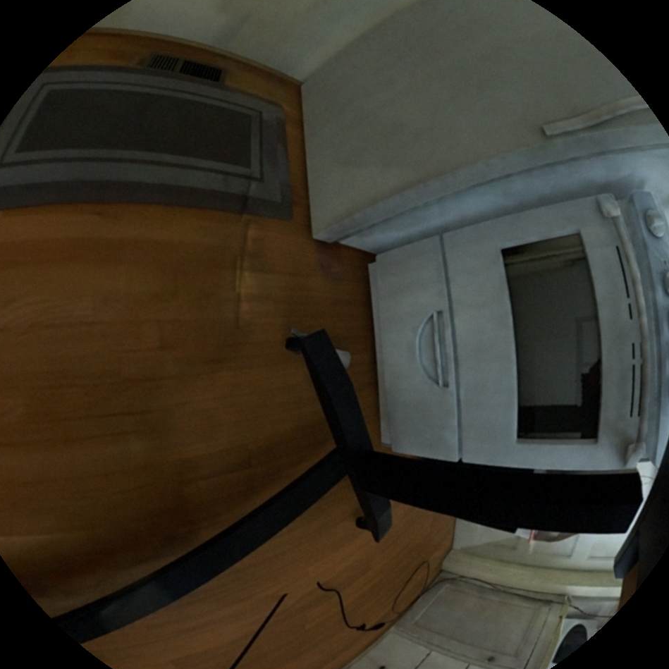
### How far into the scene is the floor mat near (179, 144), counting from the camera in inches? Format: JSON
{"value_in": 18.8}

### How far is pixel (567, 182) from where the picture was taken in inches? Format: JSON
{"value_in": 14.9}

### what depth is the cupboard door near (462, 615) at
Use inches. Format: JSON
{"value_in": 30.8}

